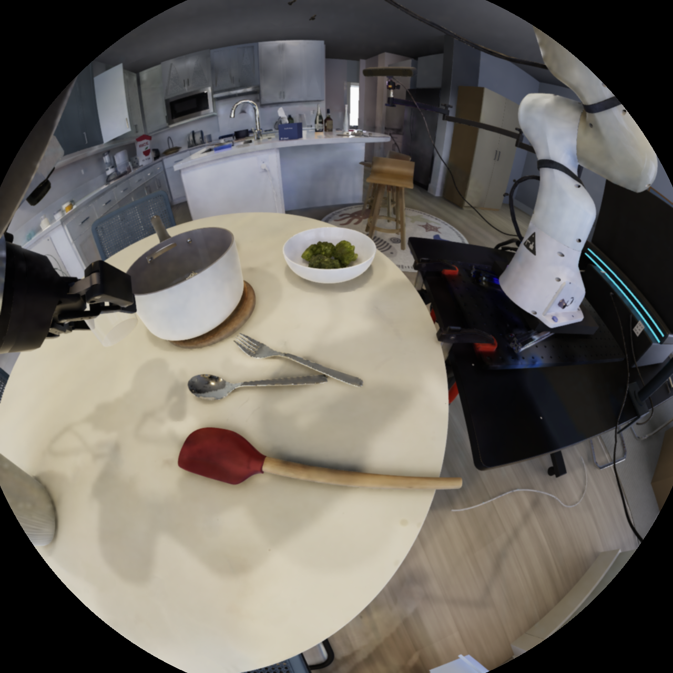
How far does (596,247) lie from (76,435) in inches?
53.10

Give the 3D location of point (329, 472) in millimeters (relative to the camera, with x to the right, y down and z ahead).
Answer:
(-7, 140, 234)

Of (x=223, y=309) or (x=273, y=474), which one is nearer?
(x=273, y=474)

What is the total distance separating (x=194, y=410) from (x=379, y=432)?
238 mm

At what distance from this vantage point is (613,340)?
374mm

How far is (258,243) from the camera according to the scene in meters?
0.59

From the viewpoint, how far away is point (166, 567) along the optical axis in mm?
148

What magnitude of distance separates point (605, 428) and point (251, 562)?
578 mm

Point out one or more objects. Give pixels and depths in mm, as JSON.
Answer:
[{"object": "white pot", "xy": [165, 284], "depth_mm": 414}, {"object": "red spatula", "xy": [228, 463], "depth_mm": 234}, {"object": "silver fork", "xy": [354, 381], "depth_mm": 322}, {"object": "chair", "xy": [102, 218], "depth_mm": 787}, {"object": "food", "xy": [344, 258], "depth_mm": 450}, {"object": "silver spoon", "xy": [202, 390], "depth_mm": 299}]

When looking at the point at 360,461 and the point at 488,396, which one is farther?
the point at 488,396

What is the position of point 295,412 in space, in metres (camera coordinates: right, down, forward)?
(-0.049, 0.092, 0.295)

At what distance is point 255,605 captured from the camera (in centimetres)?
13.8

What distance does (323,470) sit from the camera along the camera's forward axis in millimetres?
236

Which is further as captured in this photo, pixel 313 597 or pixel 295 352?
pixel 295 352

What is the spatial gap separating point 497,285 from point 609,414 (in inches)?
14.91

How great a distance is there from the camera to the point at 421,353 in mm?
357

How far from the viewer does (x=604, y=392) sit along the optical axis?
29.6cm

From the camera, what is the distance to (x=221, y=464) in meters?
0.23
